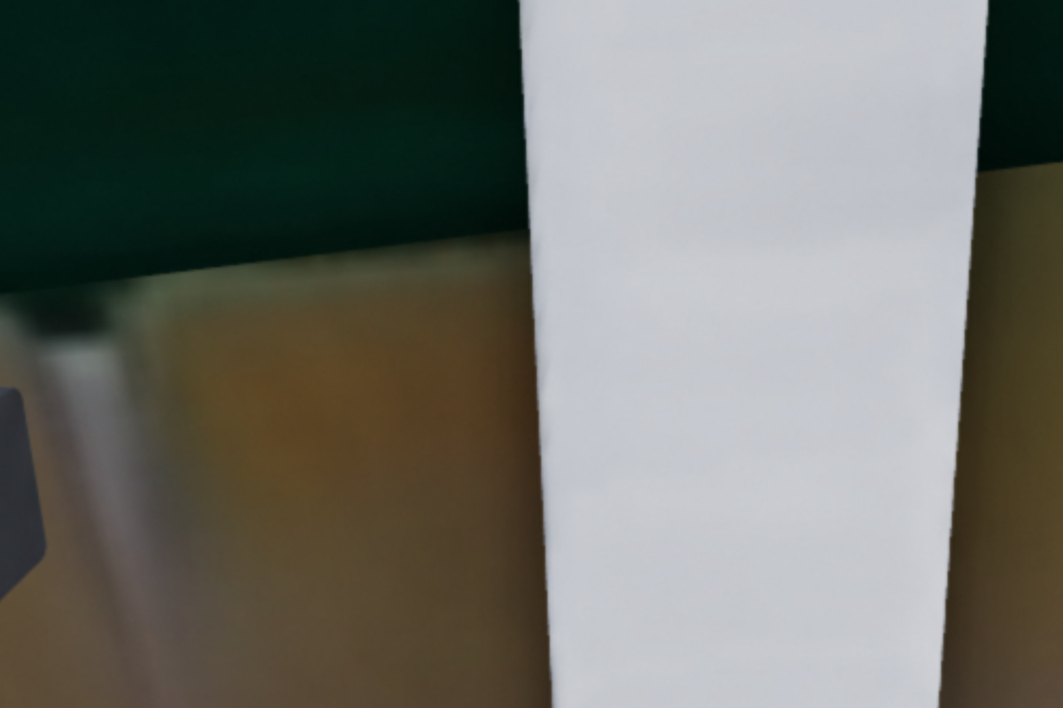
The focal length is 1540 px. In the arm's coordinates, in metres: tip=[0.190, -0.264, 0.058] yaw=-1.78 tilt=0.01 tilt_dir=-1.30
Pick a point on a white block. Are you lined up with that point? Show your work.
White block: at (738, 240)
Spot straight below the gripper: (731, 253)
Offset right in the image ≈ 0.001 m
Offset up in the image ≈ 0.001 m
Image right, in the arm's axes = (cos(yaw), sin(yaw)) = (cos(-1.78), sin(-1.78)) = (-0.208, -0.978)
Image up, in the arm's axes = (-sin(yaw), cos(yaw)) = (0.978, -0.208)
Move = offset right · image right + offset up · image up = 0.001 · (-0.208, -0.978) + 0.001 · (0.978, -0.208) = (0.001, -0.001) m
Goal = tip + move = (0.190, -0.264) + (0.001, -0.001) = (0.191, -0.265) m
Length of the move = √(0.001² + (-0.001)²) = 0.001 m
Lined up (within 0.02 m)? 0.001 < 0.02, so yes
